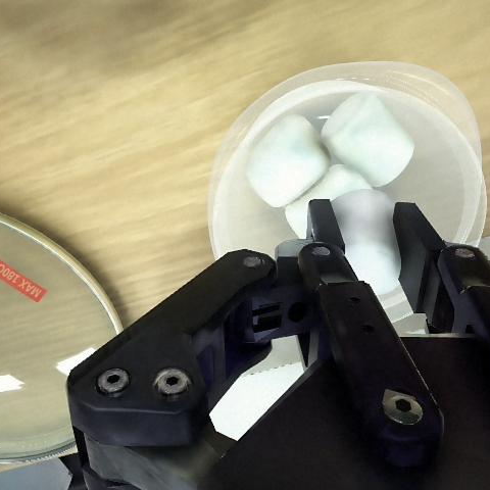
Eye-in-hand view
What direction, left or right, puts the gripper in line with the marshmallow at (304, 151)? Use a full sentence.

Aligning the TCP with the marshmallow at (304, 151) requires a shift to the left.

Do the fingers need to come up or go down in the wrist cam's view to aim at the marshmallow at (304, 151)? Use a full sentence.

Seen from the hand camera, aiming at the marshmallow at (304, 151) calls for a shift up.

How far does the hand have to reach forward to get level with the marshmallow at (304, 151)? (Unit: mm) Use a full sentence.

Projected onto the approach axis, the distance from the fingertips to the marshmallow at (304, 151) comes to 26 millimetres.

